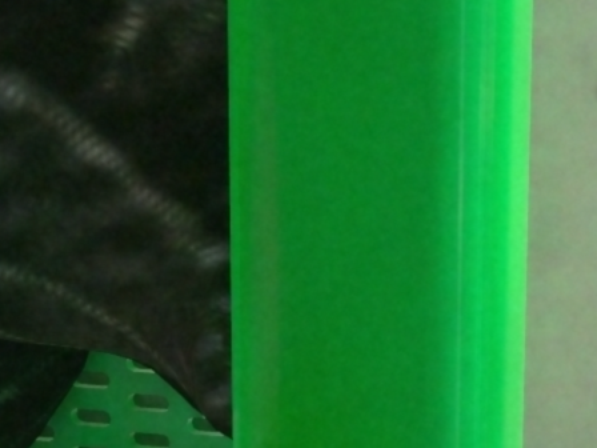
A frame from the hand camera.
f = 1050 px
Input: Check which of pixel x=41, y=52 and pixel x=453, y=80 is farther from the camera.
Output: pixel x=41, y=52
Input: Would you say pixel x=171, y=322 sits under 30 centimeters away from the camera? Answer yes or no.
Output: yes
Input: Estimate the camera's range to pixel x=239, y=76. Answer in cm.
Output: 8.5 centimeters
